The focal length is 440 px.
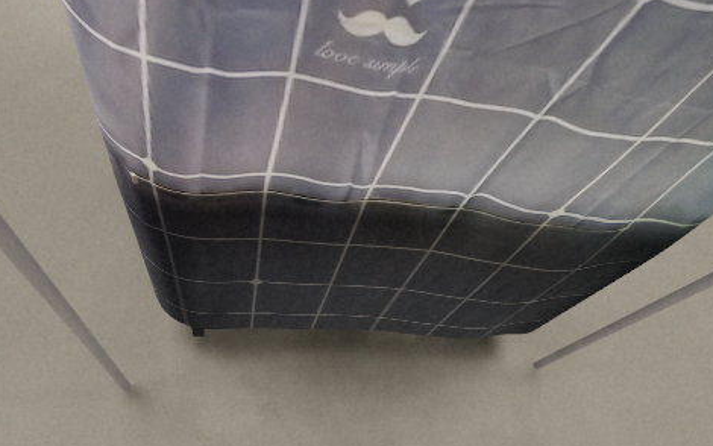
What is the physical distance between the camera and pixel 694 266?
1.826 m

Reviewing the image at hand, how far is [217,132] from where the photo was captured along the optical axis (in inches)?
20.32

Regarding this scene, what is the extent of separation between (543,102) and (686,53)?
139 mm

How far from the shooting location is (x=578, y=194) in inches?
26.88

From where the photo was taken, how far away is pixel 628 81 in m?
0.510

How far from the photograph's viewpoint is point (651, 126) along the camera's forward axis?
22.69 inches

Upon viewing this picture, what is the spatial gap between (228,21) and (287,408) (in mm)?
1015

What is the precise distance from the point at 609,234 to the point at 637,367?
0.979 meters

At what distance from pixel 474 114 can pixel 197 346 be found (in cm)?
98.6

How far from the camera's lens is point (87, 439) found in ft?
3.288

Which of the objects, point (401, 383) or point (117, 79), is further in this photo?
point (401, 383)

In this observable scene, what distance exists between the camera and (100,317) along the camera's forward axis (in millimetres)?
1163

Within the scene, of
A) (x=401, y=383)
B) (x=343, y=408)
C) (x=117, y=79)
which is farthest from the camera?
(x=401, y=383)

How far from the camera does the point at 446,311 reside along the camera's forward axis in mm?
1031

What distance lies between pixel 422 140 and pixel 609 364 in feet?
4.246

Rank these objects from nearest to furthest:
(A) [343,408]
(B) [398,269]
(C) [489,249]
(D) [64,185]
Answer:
(C) [489,249], (B) [398,269], (A) [343,408], (D) [64,185]

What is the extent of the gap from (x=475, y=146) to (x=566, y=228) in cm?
28.0

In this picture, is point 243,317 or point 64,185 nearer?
point 243,317

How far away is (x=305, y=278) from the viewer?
855mm

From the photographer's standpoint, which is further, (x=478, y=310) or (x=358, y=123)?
(x=478, y=310)

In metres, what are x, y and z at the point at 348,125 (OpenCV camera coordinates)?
(-0.011, -0.116, 0.528)

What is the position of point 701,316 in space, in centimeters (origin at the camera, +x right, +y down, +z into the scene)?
(126.7, 34.7, 168.7)

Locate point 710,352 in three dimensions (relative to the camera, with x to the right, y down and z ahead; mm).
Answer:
(1237, 457, 1601)
